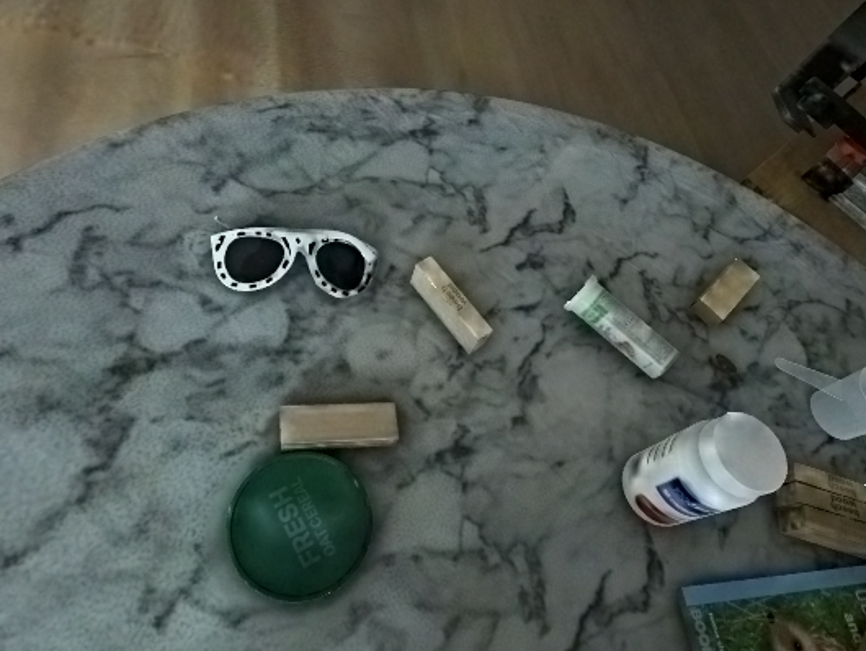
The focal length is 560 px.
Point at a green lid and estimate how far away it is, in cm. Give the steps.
Pixel: (296, 537)
Edges: (299, 451), (299, 601)
Size in the image = 601 - 451 = 150 px
Actual size ≈ 8.4 cm
Depth = focal length · actual size / size in the image = 560 · 8.4 / 150 = 31.4 cm
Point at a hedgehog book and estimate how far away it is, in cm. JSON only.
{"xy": [812, 632], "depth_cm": 36.8}
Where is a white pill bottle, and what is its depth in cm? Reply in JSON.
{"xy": [651, 476], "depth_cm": 36.3}
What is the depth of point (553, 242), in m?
0.49
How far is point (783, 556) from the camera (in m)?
0.40
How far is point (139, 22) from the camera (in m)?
1.56
